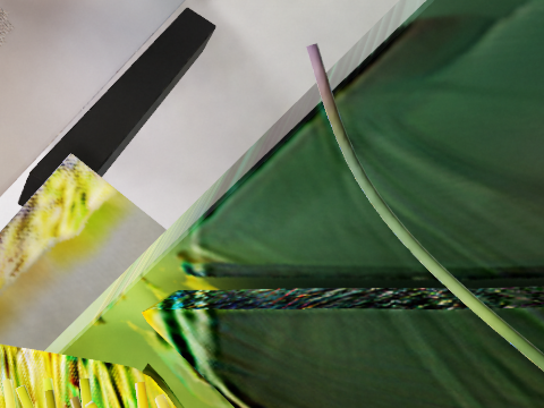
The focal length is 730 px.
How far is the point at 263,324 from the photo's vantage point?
0.632ft

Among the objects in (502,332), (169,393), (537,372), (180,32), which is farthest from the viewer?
(180,32)

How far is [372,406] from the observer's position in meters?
0.19

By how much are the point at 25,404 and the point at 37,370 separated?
0.03m

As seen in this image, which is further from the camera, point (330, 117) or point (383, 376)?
point (383, 376)

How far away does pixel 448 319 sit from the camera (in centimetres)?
18.0

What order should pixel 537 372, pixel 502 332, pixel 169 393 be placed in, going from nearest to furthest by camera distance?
pixel 502 332
pixel 537 372
pixel 169 393

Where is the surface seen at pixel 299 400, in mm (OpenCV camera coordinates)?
(7, 53, 197)

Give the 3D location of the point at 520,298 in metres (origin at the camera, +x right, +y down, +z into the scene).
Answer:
(0.060, 0.023, 0.178)

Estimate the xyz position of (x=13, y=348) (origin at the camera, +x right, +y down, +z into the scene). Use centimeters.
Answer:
(-8.6, 4.8, 23.9)

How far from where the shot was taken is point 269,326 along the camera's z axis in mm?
192

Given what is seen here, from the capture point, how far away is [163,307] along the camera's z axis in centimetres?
20.0

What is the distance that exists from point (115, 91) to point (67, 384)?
476mm

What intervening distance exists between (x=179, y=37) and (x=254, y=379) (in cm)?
62.2

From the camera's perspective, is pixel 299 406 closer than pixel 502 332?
No

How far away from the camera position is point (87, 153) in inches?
23.29

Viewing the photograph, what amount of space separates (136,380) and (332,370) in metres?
0.05

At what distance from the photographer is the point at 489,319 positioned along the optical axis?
0.477 ft

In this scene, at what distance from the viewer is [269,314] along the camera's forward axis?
0.19 metres

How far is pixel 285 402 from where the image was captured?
0.20 m

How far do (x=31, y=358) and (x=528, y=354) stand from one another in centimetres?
15.7

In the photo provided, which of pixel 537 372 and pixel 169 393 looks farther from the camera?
pixel 169 393

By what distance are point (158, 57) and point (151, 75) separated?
3.4 cm
